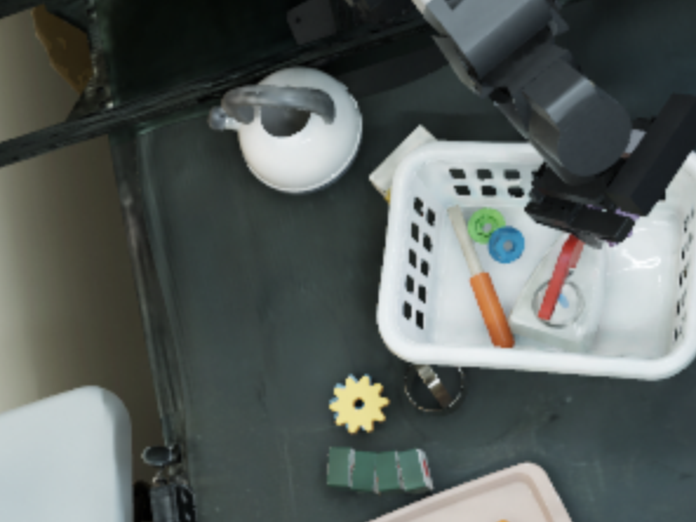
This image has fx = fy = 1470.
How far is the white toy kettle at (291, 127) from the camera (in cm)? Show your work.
True span: about 12.0 cm
Opposite edges: (248, 166), (340, 83)
Span in the image = sqrt((340 - 248)^2 + (166 - 83)^2) = 124 px
Distance from the camera = focal length * true span / span in the image = 1470 * 12.0 / 124 = 142.3 cm
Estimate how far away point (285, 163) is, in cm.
142.0
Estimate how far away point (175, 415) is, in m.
1.480
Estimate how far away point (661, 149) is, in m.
1.054
